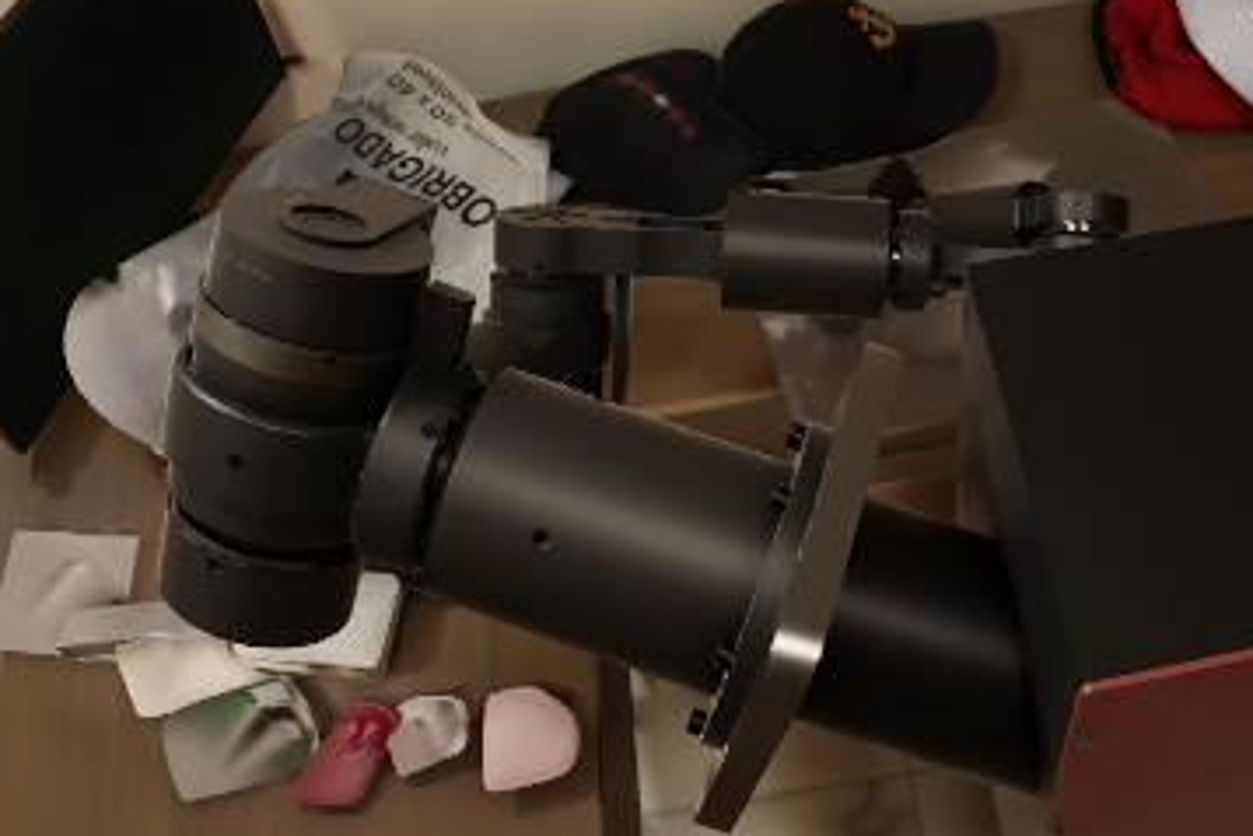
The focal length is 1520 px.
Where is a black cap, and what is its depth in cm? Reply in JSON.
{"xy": [803, 64], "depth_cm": 123.6}
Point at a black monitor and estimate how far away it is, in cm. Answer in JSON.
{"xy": [152, 71], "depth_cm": 115.8}
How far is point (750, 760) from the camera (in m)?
0.512
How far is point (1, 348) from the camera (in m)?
1.067
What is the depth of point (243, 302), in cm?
53.2
